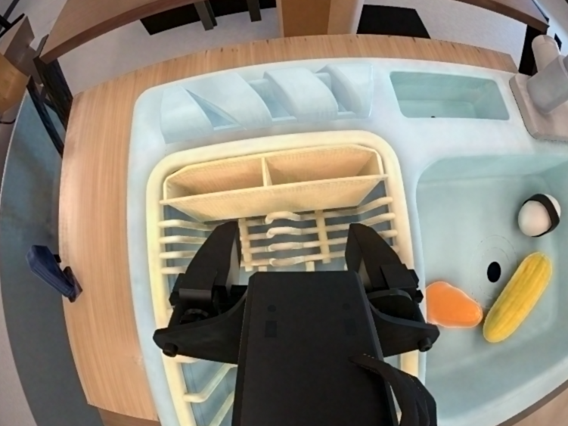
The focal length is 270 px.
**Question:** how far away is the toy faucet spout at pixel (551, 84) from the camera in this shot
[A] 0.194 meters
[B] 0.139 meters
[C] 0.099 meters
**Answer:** C

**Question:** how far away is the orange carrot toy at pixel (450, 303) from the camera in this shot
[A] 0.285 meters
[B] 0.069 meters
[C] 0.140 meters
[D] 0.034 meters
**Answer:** C

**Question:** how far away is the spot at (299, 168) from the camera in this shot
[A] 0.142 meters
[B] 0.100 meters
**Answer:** A

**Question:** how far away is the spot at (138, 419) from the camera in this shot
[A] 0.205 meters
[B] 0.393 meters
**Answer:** A

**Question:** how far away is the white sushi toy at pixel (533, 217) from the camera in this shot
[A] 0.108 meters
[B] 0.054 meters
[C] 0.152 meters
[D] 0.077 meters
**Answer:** C

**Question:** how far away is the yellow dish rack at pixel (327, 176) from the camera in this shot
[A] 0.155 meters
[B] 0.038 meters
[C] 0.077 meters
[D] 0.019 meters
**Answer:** A

